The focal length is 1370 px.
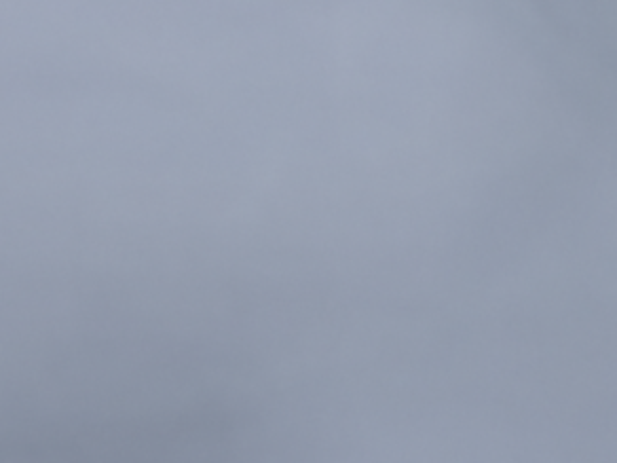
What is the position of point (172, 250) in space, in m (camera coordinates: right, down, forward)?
(-0.014, 0.002, 0.136)

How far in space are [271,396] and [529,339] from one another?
2.5cm

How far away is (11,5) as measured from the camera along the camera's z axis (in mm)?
147

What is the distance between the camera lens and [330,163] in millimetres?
135

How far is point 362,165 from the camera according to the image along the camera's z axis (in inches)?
5.26

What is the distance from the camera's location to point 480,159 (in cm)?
13.1

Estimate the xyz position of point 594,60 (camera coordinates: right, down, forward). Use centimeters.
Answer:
(2.7, -1.6, 12.9)

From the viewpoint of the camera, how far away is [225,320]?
5.24 inches

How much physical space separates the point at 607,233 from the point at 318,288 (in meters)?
0.028

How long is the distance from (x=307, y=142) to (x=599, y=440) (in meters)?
0.040

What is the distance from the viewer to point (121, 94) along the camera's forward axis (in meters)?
0.142

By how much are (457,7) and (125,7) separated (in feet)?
0.116

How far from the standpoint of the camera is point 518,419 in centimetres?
12.5

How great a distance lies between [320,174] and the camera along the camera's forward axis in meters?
0.135

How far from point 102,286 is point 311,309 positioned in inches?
0.85

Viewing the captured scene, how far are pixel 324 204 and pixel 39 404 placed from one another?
0.035m

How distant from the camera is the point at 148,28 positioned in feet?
0.472

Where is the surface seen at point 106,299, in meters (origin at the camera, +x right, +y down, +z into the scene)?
(-0.020, 0.007, 0.136)
